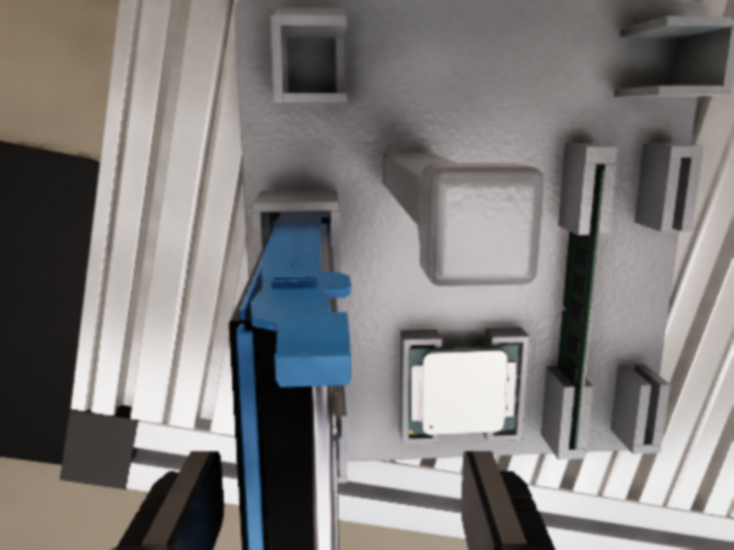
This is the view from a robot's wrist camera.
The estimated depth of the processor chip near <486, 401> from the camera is 11.5 inches.
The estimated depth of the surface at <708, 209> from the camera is 11.8 inches.
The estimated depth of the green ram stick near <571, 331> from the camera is 11.5 inches.
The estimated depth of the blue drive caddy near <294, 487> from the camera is 5.7 inches.
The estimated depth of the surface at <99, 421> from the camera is 12.0 inches.
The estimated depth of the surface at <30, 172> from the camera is 40.8 inches.
